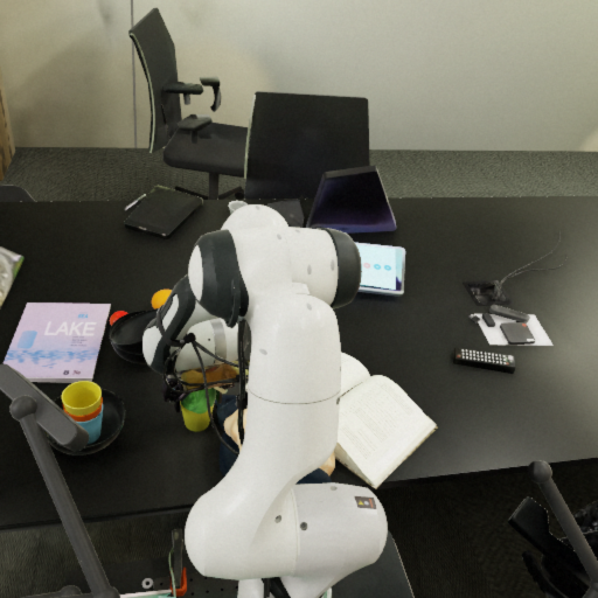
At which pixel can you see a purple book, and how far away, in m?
(43, 328), 1.619 m

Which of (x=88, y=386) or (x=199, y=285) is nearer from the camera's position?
(x=199, y=285)

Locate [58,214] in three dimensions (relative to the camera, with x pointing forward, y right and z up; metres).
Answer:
(2.064, -0.774, 0.273)

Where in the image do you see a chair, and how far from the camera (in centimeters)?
(218,157), 308.0 centimeters

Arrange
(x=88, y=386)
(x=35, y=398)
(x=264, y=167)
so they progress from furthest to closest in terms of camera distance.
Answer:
(x=264, y=167) > (x=88, y=386) > (x=35, y=398)

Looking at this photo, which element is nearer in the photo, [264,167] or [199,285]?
[199,285]

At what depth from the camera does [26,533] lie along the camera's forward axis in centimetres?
197.1

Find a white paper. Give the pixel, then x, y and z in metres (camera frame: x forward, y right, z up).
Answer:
[535,326], at (1.862, 0.688, -0.080)

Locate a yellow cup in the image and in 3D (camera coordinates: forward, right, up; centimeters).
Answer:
(201, 424), at (141.0, -21.5, -27.6)

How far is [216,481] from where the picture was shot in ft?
4.367

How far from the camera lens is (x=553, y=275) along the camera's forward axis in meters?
2.093

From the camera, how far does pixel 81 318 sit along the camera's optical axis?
166.4cm

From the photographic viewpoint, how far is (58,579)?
6.131 ft

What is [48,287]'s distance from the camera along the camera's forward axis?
5.798 feet

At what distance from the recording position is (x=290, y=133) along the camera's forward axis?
2.428m

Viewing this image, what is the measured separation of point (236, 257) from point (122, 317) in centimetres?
95.5

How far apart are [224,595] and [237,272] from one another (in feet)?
2.157

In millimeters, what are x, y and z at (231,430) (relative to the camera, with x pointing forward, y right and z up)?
(1340, -141, -275)

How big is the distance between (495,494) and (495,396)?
81.8 cm

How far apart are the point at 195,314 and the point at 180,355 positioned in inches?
5.84

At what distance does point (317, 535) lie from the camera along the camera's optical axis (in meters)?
0.762
